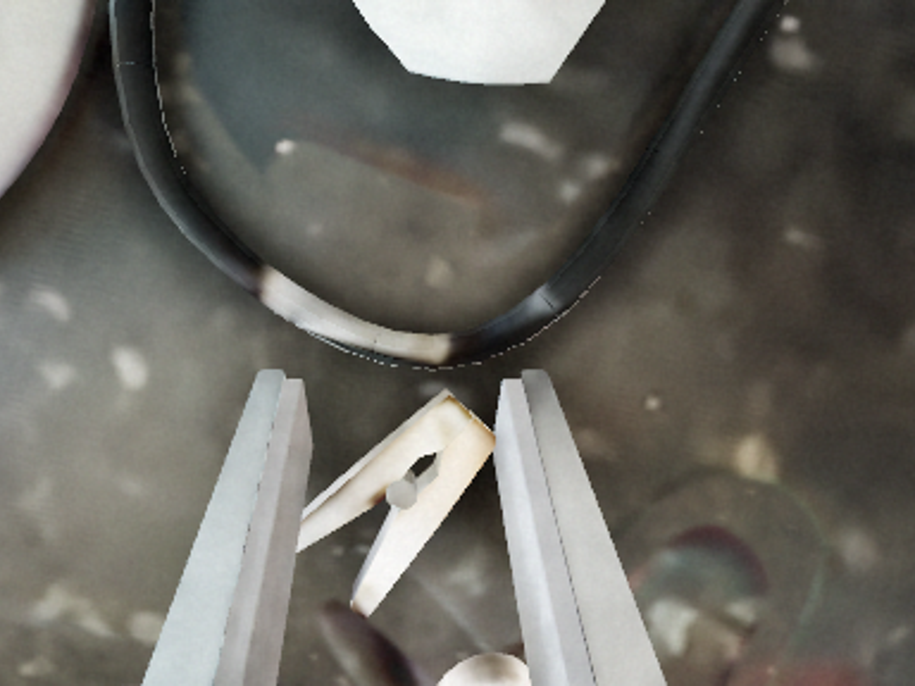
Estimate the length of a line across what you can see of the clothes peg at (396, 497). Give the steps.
Real size ≈ 1.8 cm
Opposite edges: (358, 462), (433, 531)
Apparent size = √((433 − 358)² + (531 − 462)²) = 102 px
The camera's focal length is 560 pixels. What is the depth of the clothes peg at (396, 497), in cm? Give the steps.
Distance = focal length × real size ÷ apparent size = 560 × 1.8 ÷ 102 = 9.9 cm
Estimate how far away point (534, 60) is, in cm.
7.8
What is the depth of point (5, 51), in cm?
9.0
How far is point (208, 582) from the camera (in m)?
0.07
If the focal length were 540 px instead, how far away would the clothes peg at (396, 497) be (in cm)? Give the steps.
Distance = focal length × real size ÷ apparent size = 540 × 1.8 ÷ 102 = 9.5 cm
